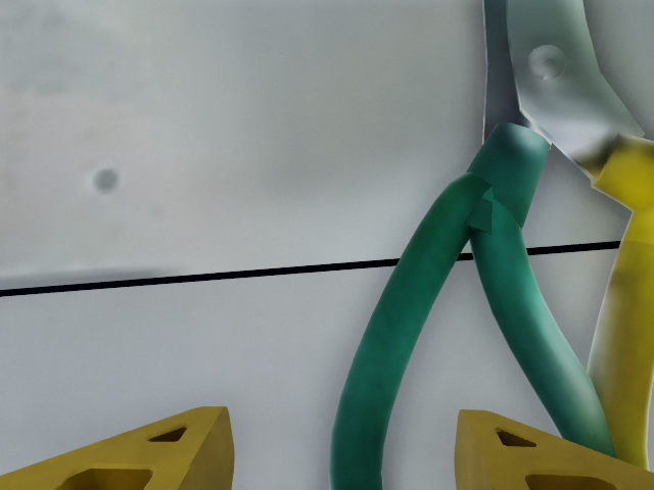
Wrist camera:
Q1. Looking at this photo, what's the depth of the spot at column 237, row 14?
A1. approx. 14.0cm

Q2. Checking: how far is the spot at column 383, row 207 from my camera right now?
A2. approx. 12.7cm

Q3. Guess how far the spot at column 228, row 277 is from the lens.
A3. approx. 12.9cm

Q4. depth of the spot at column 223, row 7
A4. approx. 14.1cm

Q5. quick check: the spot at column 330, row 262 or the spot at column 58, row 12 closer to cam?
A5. the spot at column 330, row 262

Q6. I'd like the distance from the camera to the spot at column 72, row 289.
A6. approx. 13.3cm

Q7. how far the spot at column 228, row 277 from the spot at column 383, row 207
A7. approx. 4.1cm

